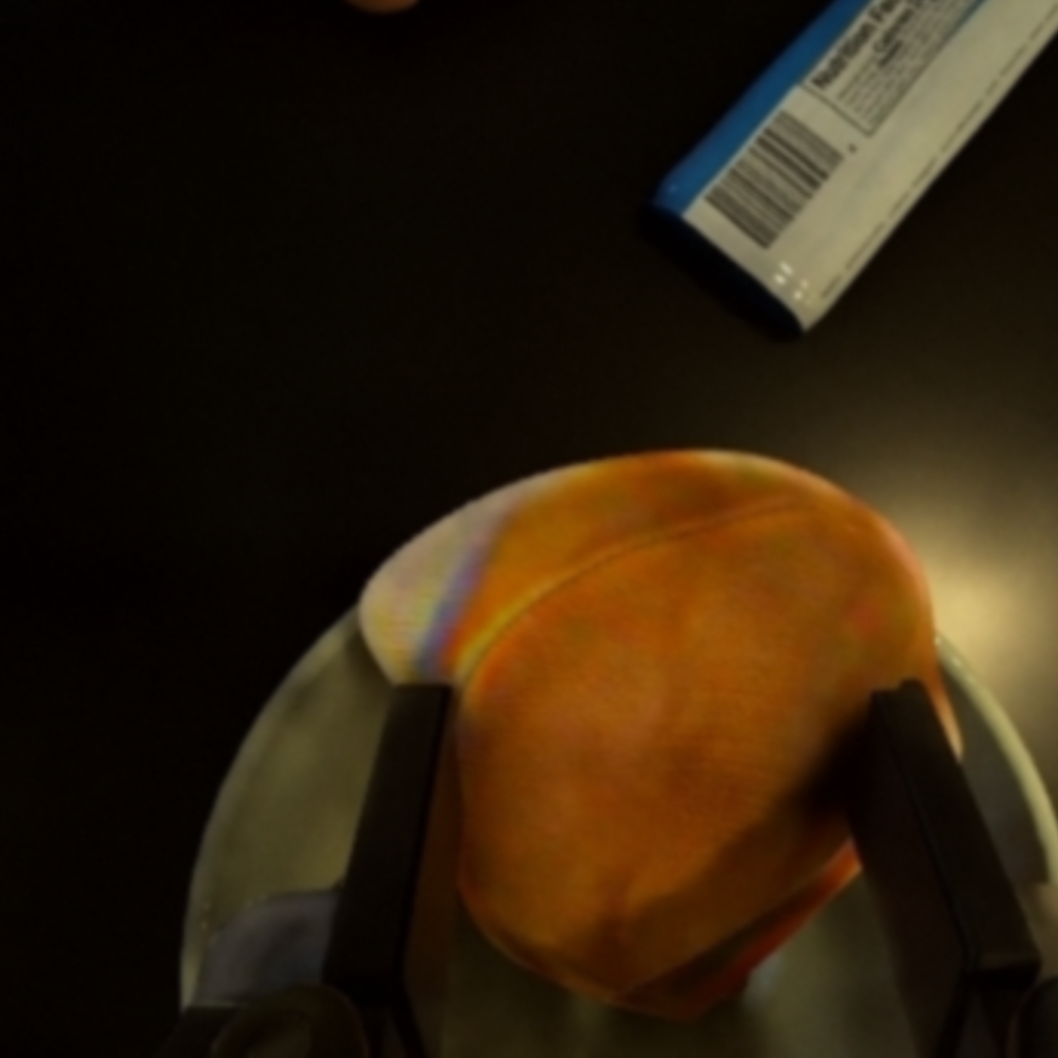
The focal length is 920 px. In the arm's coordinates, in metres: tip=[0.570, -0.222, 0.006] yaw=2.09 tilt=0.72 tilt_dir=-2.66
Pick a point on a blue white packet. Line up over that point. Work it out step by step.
Blue white packet: pixel (820, 194)
Going straight down, the gripper lands at: (627, 694)
Gap right in the picture ~ 0.040 m
Gap up in the picture ~ 0.099 m
Picture right, in the arm's axes = (cos(yaw), sin(yaw)) = (cos(2.09), sin(2.09)) = (-0.496, 0.868)
Picture up, in the arm's axes = (-sin(yaw), cos(yaw)) = (-0.868, -0.496)
Move = gap right * picture right + gap up * picture up = 0.040 * (-0.496, 0.868) + 0.099 * (-0.868, -0.496) = (-0.106, -0.014) m
Target = tip + move = (0.570, -0.222) + (-0.106, -0.014) = (0.464, -0.236) m
Length of the move = sqrt((-0.106)**2 + (-0.014)**2) = 0.107 m
Lined up to begin with (within 0.02 m)? 0.107 >= 0.02, so no
